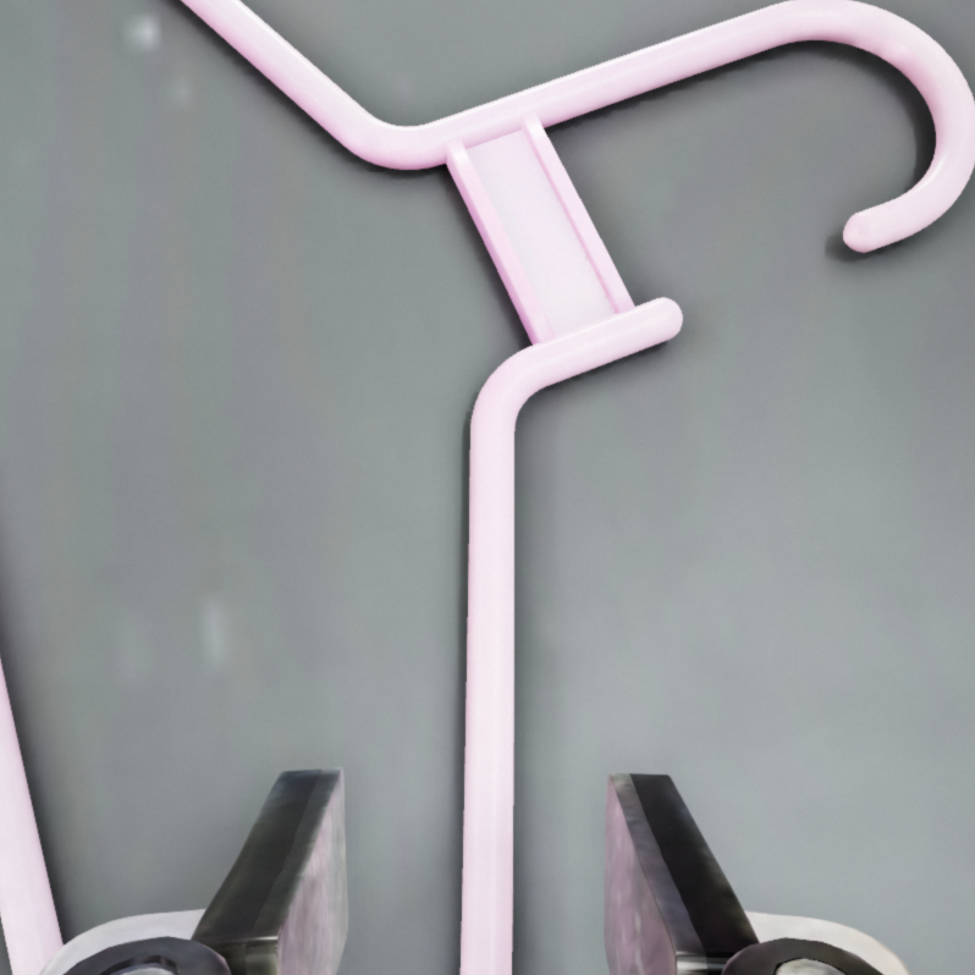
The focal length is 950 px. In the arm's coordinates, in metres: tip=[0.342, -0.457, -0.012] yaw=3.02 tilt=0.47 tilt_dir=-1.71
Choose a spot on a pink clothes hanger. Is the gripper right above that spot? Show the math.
Pink clothes hanger: at (514, 218)
Going straight down, the gripper lands at: (471, 850)
Error right in the image ≈ 0.008 m
Error up in the image ≈ 0.107 m
Image right, in the arm's axes = (cos(yaw), sin(yaw)) = (cos(3.02), sin(3.02)) = (-0.993, 0.121)
Image up, in the arm's axes = (-sin(yaw), cos(yaw)) = (-0.121, -0.993)
Move = error right × image right + error up × image up = 0.008 × (-0.993, 0.121) + 0.107 × (-0.121, -0.993) = (-0.021, -0.105) m
Goal = tip + move = (0.342, -0.457) + (-0.021, -0.105) = (0.321, -0.562) m
Distance to move = √((-0.021)² + (-0.105)²) = 0.107 m
Lined up (within 0.02 m)? 0.107 ≥ 0.02, so no
